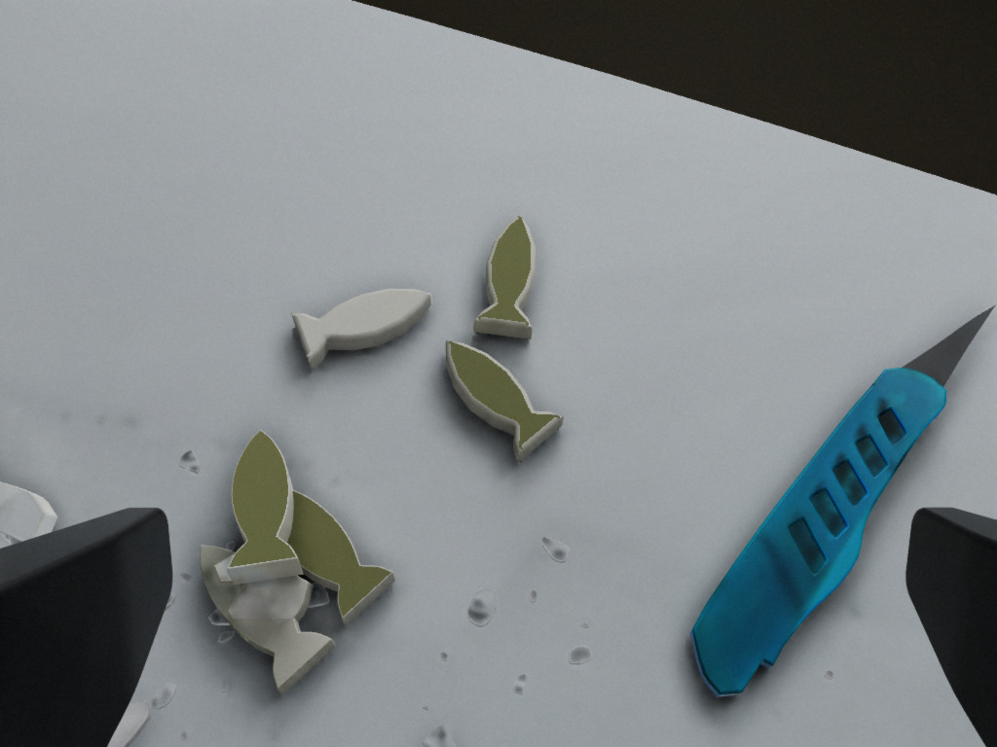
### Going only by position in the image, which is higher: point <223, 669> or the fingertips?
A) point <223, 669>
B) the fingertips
B

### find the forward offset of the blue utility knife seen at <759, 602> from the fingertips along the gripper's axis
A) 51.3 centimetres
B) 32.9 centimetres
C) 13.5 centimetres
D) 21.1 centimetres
D

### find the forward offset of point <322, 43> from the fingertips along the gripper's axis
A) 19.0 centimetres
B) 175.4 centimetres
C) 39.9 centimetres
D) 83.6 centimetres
C

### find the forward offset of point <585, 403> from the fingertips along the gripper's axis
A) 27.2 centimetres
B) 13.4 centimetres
A

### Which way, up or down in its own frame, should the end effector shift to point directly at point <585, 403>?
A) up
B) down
B

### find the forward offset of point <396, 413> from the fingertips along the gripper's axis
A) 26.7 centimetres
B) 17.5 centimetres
A

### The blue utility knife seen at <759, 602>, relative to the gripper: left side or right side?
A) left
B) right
B

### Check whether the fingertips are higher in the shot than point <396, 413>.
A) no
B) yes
A

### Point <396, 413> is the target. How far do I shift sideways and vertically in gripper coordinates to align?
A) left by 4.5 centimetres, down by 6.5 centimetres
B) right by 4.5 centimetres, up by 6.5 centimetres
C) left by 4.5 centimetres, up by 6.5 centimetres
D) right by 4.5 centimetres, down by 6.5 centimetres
A

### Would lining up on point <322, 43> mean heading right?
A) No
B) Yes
A

